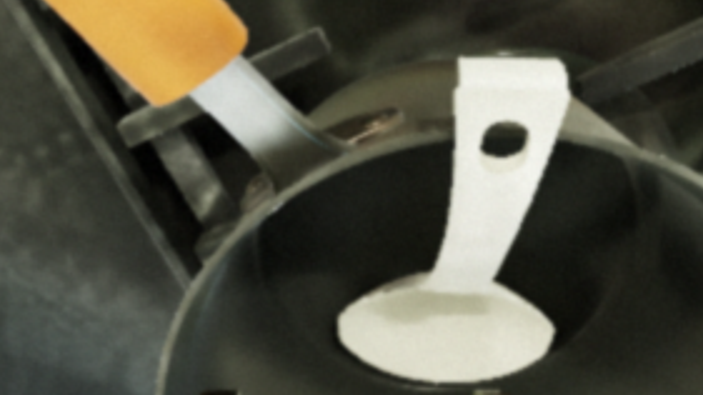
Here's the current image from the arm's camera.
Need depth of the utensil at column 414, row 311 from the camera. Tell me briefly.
The camera is 31.0 cm from the utensil at column 414, row 311.

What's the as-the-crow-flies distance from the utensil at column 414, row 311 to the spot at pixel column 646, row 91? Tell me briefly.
~13.8 cm

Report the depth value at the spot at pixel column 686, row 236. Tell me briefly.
About 24.5 cm from the camera.

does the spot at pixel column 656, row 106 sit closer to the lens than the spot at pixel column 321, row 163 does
nope

